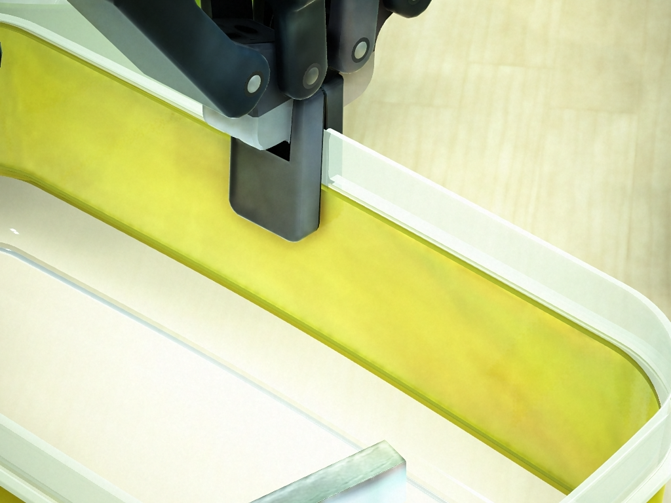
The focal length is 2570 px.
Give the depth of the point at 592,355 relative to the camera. approx. 0.524 m
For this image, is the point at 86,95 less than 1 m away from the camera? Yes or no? yes
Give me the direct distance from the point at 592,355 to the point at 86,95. approx. 0.150 m
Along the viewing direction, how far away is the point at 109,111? approx. 0.603 m
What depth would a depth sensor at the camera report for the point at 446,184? approx. 0.728 m
